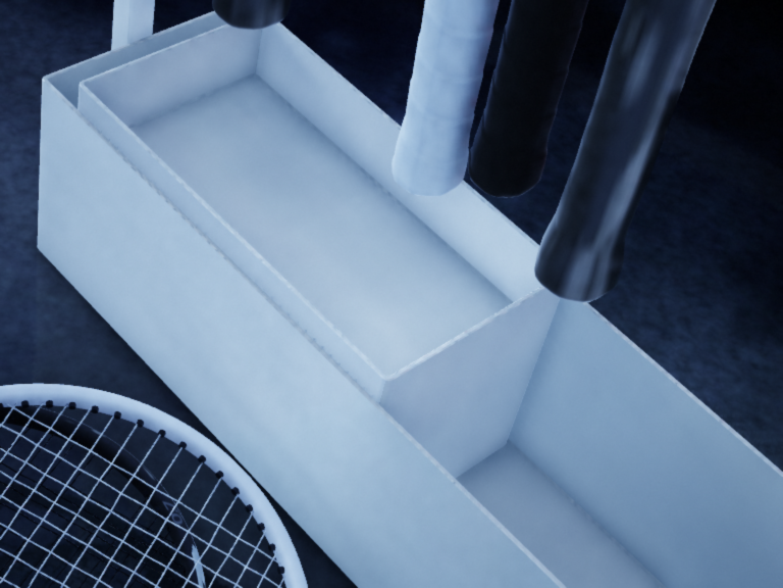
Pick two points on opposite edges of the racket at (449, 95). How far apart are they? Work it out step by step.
Real size ≈ 2.4 cm
Endpoints: (410, 88), (476, 101)
Apparent size = √((476 − 410)² + (101 − 88)²) = 67 px
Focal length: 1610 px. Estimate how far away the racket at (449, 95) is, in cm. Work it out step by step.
Depth = focal length × real size ÷ apparent size = 1610 × 2.4 ÷ 67 = 57.7 cm
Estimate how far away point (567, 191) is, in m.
0.509
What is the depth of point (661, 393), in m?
0.598
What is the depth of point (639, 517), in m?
0.637
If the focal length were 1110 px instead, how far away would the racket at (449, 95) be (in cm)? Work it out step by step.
Depth = focal length × real size ÷ apparent size = 1110 × 2.4 ÷ 67 = 39.8 cm
